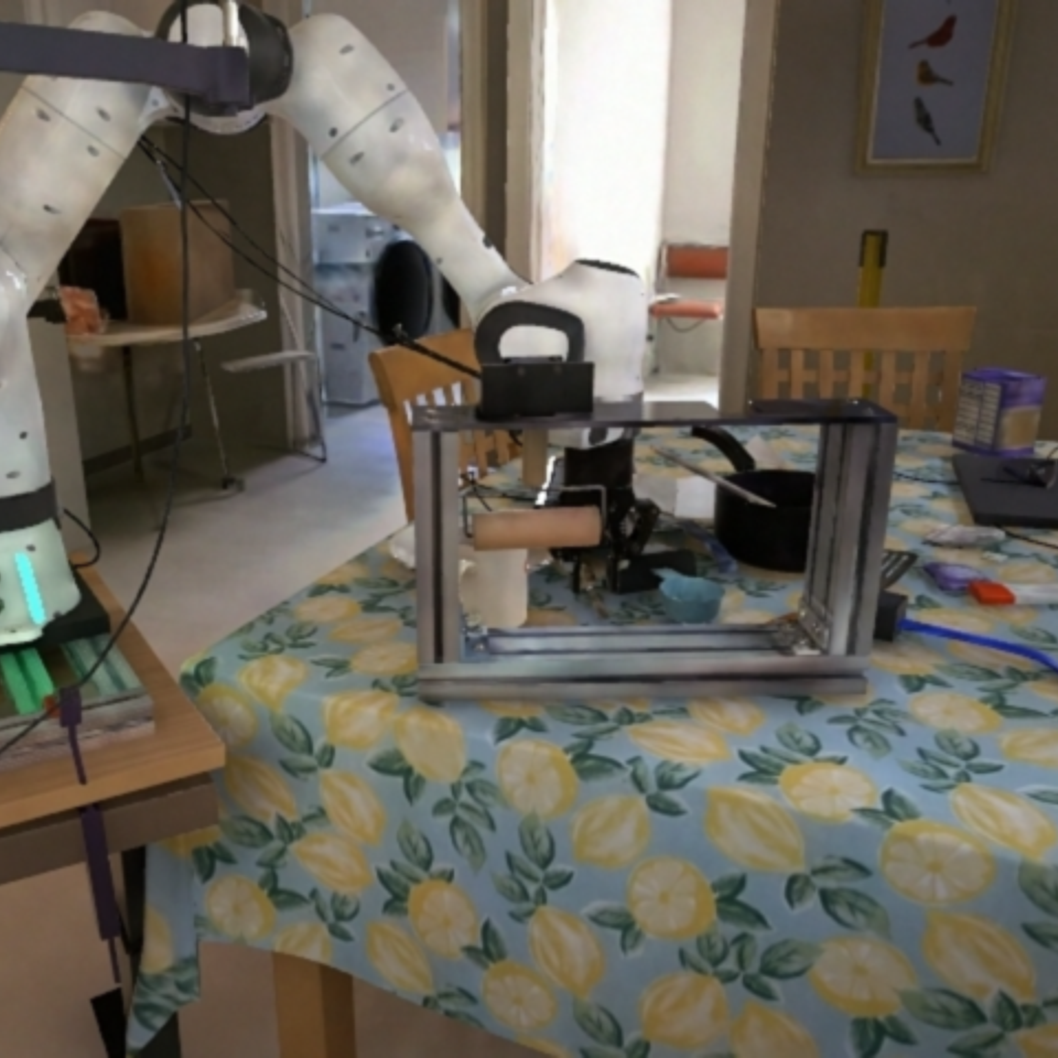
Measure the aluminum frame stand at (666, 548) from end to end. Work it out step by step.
Physical span ≈ 42.0 cm
Endpoints: (414, 553), (883, 545)
Apparent span = √((883 − 414)² + (553 − 545)²) = 469 px
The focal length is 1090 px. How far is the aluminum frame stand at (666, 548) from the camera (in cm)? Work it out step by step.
Distance from the camera = focal length × physical span / apparent span = 1090 × 42.0 / 469 = 97.6 cm
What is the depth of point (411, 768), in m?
1.011
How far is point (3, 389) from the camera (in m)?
1.042
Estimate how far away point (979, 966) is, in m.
0.821
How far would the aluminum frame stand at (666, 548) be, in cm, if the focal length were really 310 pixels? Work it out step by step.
Distance from the camera = focal length × physical span / apparent span = 310 × 42.0 / 469 = 27.8 cm
